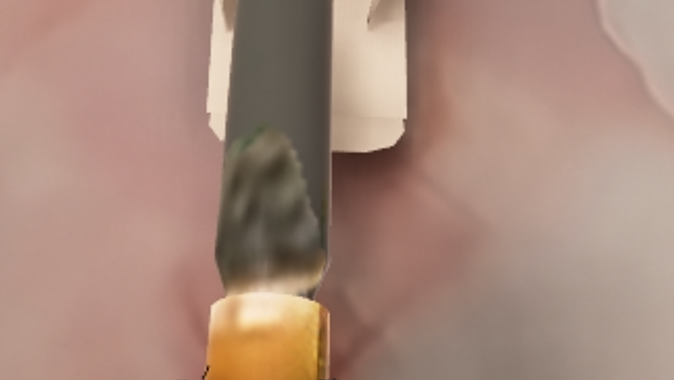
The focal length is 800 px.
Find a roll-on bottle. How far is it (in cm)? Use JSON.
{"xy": [293, 249], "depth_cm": 10.7}
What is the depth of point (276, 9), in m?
0.124
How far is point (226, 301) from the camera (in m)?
0.105
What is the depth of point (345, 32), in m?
0.167
